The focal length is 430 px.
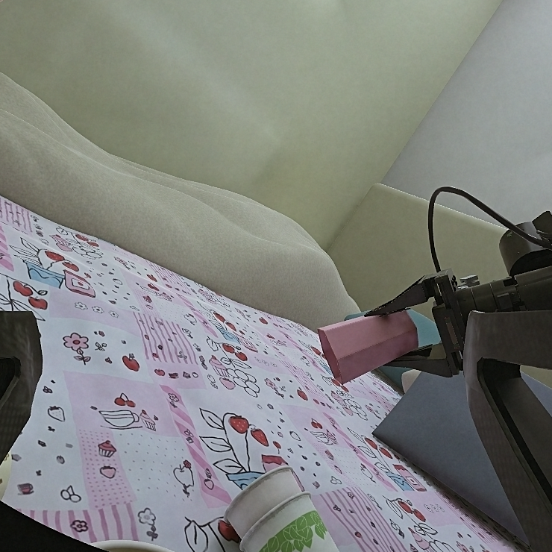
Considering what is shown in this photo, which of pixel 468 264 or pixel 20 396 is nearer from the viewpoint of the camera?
pixel 20 396

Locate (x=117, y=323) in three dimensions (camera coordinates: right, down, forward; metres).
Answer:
(-0.208, 0.062, 0.569)

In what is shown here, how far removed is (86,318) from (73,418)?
0.560 ft

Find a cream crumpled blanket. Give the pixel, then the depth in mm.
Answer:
[193,233], 1096 mm

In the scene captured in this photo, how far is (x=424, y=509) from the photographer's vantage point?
2.115 feet

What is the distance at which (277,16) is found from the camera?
1745mm

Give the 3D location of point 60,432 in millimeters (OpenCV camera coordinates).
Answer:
(-181, 131, 364)

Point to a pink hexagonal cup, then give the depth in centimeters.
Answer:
[349,357], 45.9 centimeters

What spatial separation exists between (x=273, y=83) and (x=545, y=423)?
6.448 ft

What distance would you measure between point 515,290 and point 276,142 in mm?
1685

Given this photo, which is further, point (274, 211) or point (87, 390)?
point (274, 211)

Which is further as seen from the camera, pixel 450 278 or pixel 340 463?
pixel 340 463

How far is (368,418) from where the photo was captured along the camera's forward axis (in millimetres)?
890

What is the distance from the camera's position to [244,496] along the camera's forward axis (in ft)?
1.181

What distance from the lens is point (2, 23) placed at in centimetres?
135.6

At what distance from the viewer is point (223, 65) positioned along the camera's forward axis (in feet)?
5.647

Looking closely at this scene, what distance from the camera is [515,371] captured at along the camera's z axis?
8.4 centimetres

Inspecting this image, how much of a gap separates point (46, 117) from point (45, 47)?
0.531 metres

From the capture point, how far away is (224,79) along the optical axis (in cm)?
174.6
